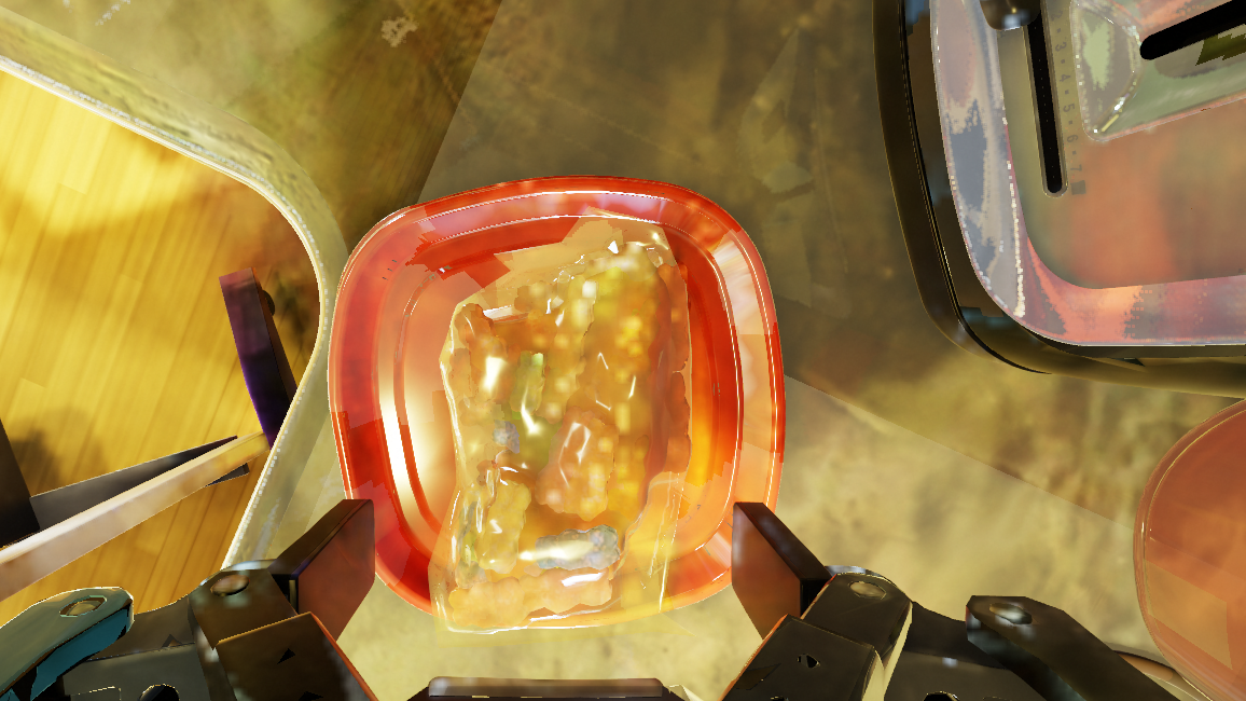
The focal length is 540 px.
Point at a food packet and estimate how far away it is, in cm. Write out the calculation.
Position in the image: (577, 470)
Edges: (555, 242), (563, 641)
Apparent size = √((563 - 555)² + (641 - 242)²) = 399 px
True size ≈ 13.2 cm
Depth = focal length · true size / apparent size = 540 · 13.2 / 399 = 17.9 cm
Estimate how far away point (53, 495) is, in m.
1.04
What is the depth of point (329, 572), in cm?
10.6
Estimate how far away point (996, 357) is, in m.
0.18
